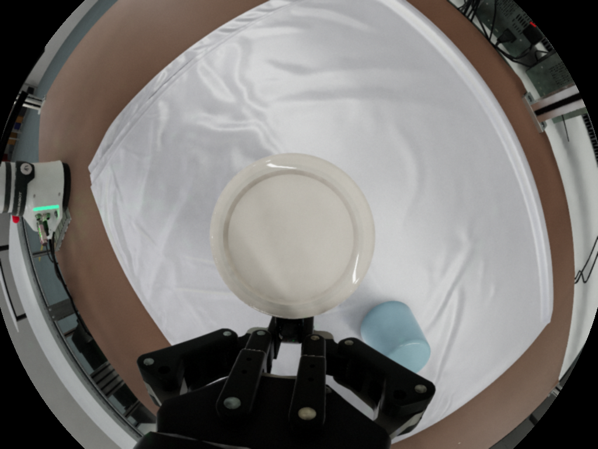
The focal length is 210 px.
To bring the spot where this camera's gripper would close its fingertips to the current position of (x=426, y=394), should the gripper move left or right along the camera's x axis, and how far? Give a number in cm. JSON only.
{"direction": "right", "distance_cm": 5.3}

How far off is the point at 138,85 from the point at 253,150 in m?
0.302

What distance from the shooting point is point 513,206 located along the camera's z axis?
22.1cm

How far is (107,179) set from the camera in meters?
0.277

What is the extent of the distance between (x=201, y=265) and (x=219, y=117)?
204 mm

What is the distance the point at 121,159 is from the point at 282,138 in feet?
0.958

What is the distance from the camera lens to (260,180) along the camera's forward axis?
0.105 metres

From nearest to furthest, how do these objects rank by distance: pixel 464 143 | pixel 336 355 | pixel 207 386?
pixel 207 386, pixel 336 355, pixel 464 143

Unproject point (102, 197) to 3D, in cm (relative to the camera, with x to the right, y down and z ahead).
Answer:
(-36.9, -5.0, 27.9)

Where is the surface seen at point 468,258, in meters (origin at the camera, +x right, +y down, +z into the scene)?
(0.241, 0.049, 0.236)

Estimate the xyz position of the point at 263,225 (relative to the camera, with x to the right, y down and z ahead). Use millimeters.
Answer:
(-18, 0, 106)

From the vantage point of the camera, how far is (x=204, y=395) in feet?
0.189

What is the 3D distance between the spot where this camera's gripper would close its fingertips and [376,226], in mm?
154

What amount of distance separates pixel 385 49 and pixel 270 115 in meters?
0.204

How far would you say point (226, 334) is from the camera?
4.04 inches

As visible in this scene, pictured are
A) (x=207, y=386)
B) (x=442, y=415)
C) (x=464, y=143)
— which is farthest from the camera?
(x=442, y=415)

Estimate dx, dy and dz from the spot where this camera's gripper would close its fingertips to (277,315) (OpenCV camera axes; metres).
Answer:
(-0.007, -0.026, -0.046)

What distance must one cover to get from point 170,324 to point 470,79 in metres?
0.630

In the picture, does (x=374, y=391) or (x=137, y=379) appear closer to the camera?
(x=374, y=391)

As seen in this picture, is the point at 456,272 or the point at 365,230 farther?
the point at 456,272

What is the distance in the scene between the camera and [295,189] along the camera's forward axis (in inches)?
4.10

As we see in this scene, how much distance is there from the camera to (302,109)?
241mm

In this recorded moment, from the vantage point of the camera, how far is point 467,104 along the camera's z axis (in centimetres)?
21.7

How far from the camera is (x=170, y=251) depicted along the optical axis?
0.889 feet

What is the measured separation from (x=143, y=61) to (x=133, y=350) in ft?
1.990

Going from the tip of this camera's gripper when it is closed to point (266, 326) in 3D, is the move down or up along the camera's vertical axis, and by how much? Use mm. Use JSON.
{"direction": "down", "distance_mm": 67}

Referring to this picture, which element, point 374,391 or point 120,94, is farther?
point 120,94
